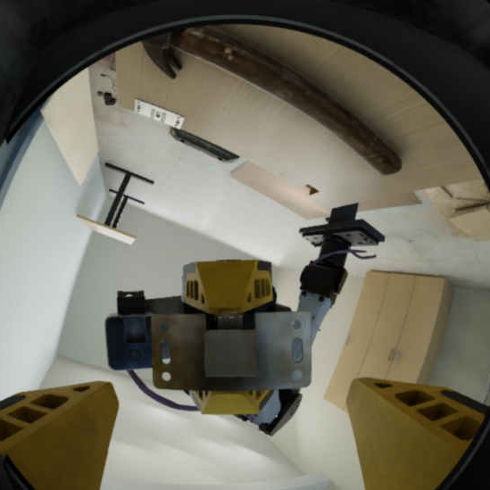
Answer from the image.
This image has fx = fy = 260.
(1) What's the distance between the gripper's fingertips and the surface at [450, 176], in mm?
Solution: 317
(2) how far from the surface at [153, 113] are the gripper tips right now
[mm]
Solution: 365
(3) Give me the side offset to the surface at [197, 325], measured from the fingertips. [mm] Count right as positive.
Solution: -16
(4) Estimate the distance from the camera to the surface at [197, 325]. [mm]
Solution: 119
